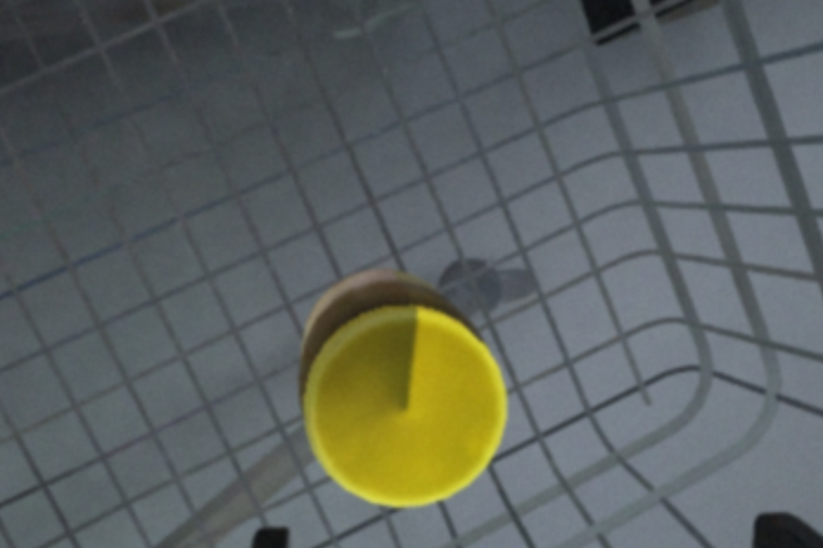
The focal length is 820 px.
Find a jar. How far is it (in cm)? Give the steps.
Pixel: (380, 380)
Edges: (304, 418), (490, 355)
Apparent size = √((490 − 304)² + (418 − 355)²) = 196 px
Real size ≈ 6.1 cm
Depth = focal length × real size / apparent size = 820 × 6.1 / 196 = 25.5 cm
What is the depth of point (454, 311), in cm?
28.1
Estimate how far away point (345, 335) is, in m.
0.253
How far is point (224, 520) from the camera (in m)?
0.477
